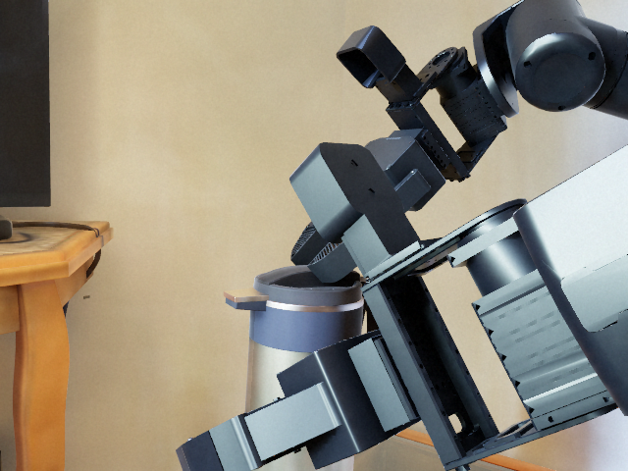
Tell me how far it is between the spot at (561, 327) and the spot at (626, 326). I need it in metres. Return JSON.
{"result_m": 0.064}
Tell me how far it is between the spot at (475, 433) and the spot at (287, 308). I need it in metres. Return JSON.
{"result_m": 0.246}
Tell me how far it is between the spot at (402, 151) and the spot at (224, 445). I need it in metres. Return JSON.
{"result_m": 0.336}
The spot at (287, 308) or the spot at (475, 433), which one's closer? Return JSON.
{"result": "spot at (475, 433)"}
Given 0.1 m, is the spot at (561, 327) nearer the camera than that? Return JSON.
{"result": false}
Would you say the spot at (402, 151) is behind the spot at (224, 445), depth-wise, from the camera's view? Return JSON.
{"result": true}
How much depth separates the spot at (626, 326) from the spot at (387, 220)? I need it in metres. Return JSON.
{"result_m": 0.135}
